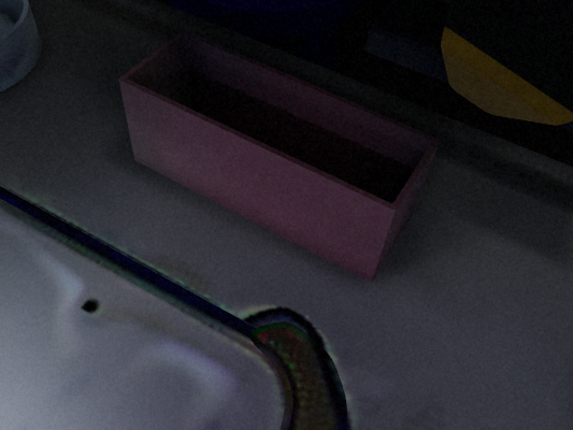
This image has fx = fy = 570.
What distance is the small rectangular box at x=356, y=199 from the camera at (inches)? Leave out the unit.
6.1
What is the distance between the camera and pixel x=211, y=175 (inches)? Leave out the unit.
7.3
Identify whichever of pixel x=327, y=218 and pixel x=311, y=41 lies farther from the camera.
pixel x=311, y=41
